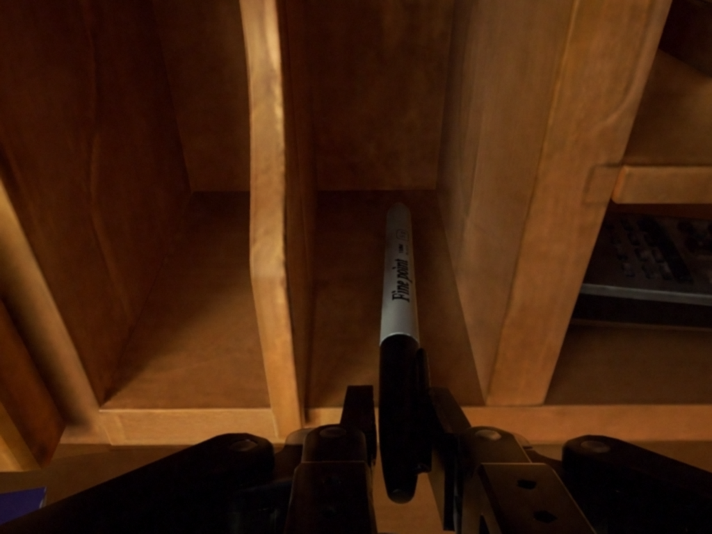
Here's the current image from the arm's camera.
Question: Camera-to-marker at x=397, y=302 range? In millimetres, please. Answer in a sentence.
Answer: In camera coordinates, the marker at x=397, y=302 has a depth of 181 millimeters.

Question: Say whether the point at x=605, y=516 sits closer to the lens than the point at x=238, y=270 does.
Answer: yes

Question: Out of the point at x=479, y=6 and the point at x=104, y=448, which one is the farther away? Answer in a sentence.
Answer: Between the point at x=479, y=6 and the point at x=104, y=448, the more distant from the lens is the point at x=104, y=448.

Question: Which one is less deep in the scene, the point at x=700, y=205 or the point at x=533, y=434? Answer in a sentence.
Answer: Looking at the point at x=700, y=205 and the point at x=533, y=434, what sits nearer the lens is the point at x=533, y=434.

